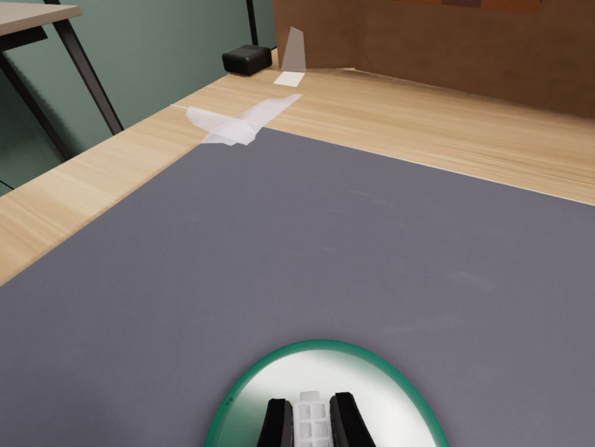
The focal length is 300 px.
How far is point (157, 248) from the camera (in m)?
0.185
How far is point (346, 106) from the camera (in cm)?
30.8
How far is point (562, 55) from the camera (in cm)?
25.0
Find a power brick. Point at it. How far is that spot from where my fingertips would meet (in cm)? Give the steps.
Where the fingertips would meet: at (311, 418), depth ≈ 9.0 cm
Power brick: at (261, 58), depth ≈ 38.4 cm
Forward = object depth - fingertip depth = 38.4 - 9.0 = 29.4 cm
Right of the fingertips ≈ -5.0 cm
Down from the fingertips ≈ -26.8 cm
Distance = √(forward² + right² + down²) = √(29.4² + (-5.0)² + (-26.8)²) = 40.1 cm
